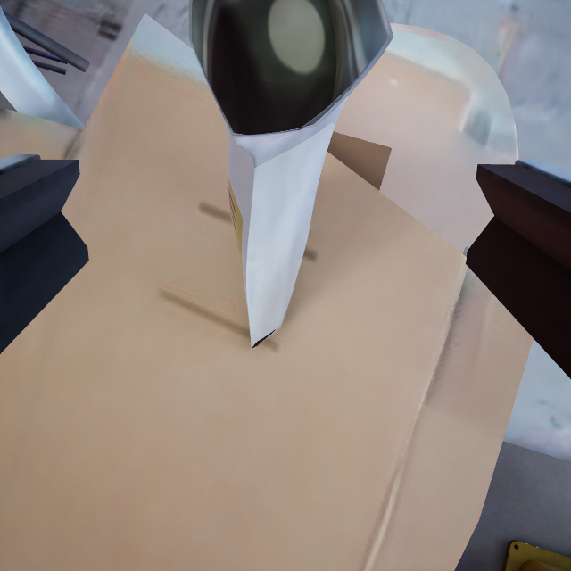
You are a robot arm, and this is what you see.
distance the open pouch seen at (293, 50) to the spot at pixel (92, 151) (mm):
209
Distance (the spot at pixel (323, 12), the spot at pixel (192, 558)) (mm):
282
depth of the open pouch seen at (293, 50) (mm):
223
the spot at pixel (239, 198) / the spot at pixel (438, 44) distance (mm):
395
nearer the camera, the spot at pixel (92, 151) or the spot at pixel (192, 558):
spot at pixel (192, 558)
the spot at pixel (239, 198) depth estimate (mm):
249
